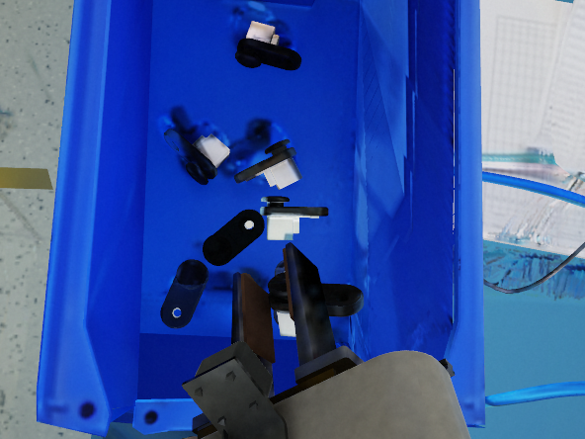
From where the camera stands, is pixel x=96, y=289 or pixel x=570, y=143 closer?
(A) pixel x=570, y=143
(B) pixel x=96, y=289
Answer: B
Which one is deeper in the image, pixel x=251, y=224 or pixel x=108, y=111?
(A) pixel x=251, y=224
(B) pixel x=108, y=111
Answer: A
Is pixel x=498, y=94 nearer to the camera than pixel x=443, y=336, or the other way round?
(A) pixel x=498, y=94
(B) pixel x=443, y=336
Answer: B
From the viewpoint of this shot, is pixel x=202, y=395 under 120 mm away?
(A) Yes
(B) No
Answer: B
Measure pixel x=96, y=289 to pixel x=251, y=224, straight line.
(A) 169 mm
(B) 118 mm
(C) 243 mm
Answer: A
